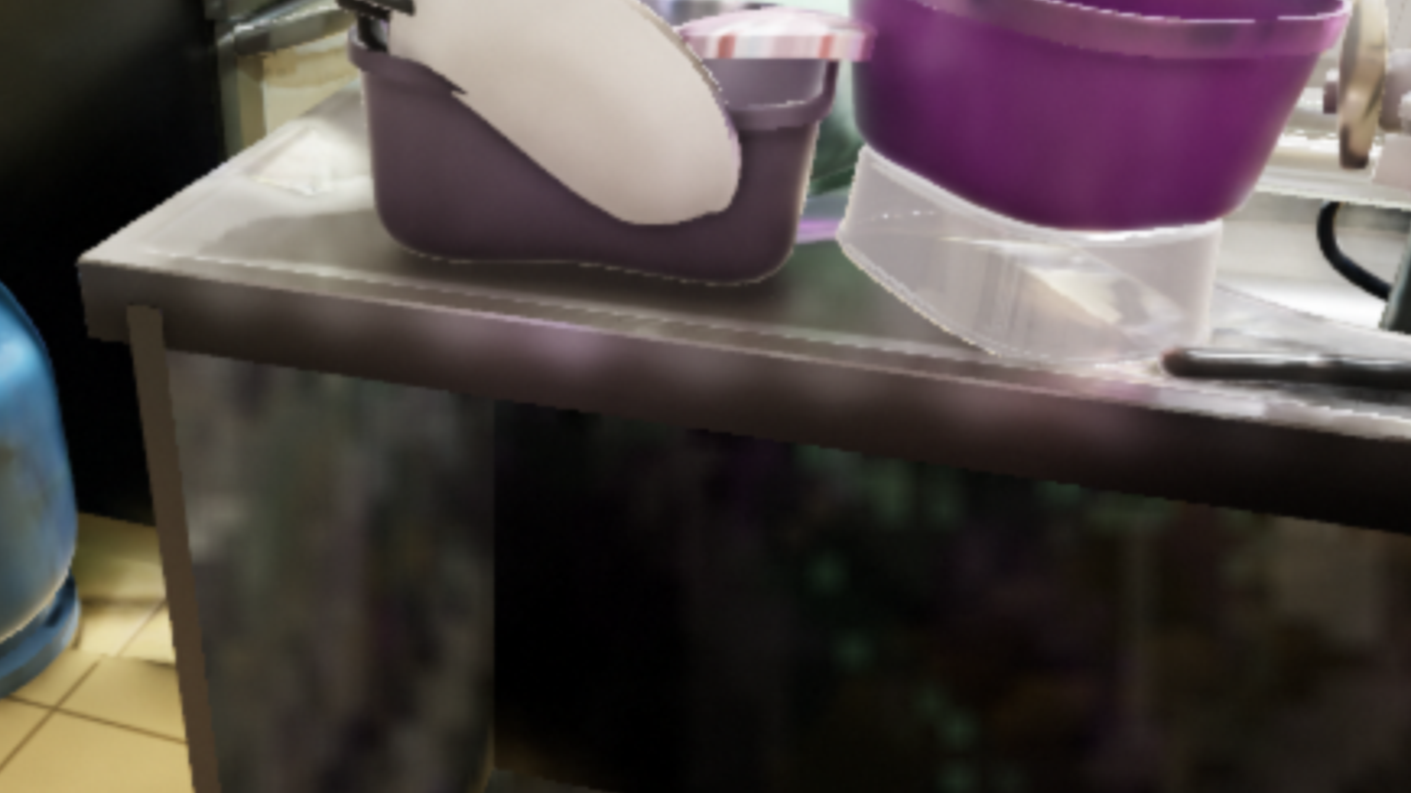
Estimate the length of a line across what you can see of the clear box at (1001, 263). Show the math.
Physical size ≈ 14.4 cm
Endpoints: (839, 229), (1209, 307)
Apparent size = sqrt((1209 - 839)^2 + (307 - 229)^2) = 378 px
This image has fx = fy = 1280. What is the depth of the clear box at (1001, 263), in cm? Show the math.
Depth = focal length * physical size / apparent size = 1280 * 14.4 / 378 = 48.8 cm
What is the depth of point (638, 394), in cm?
45.4
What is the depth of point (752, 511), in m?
0.99
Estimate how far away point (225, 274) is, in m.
0.48
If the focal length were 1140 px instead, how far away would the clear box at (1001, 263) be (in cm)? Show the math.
Depth = focal length * physical size / apparent size = 1140 * 14.4 / 378 = 43.4 cm
